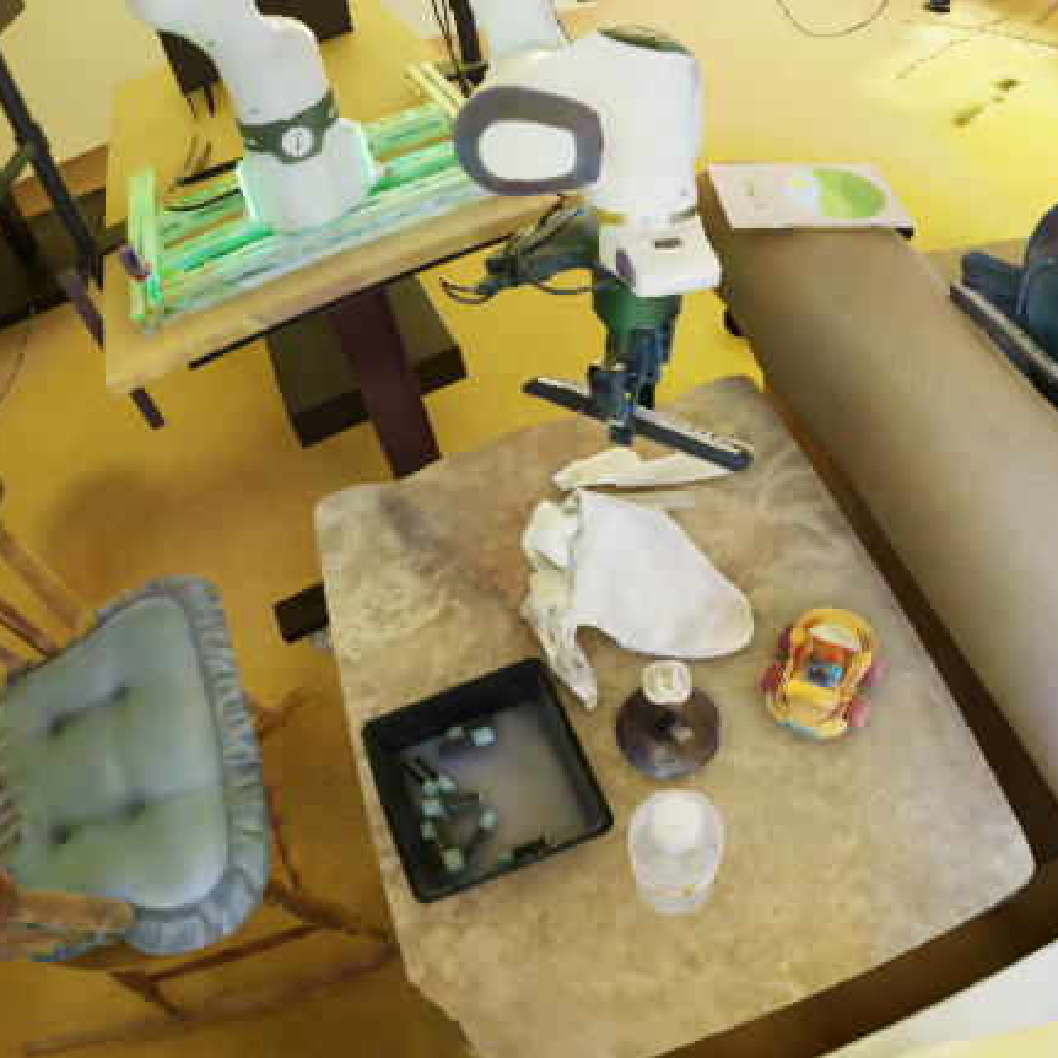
What would you say the width of the black container seen at (575,811) is in inches? Round it. Tell me briefly.
Maybe 7 inches.
Tell me the distance from the viewpoint to the white crumpled cloth seen at (661,600). (Unit: inches) Round it. Tell me briefly.
30 inches.
Work out how far the black remote control seen at (718,455) is from the camera's viewpoint. (Unit: inches) Round it. Tell me briefly.
The depth is 28 inches.
How far is the orange toy seen at (821,644) from me, looking through this camera in inches? Round it. Tell me briefly.
Roughly 28 inches.
depth of the book seen at (875,202)
(Unit: inches) Round it. Tell me briefly.
37 inches.
From where this photo was taken, how far away is the chair cushion seen at (62,776) in inches? Round it. Tell me briefly.
The camera is 33 inches from the chair cushion seen at (62,776).
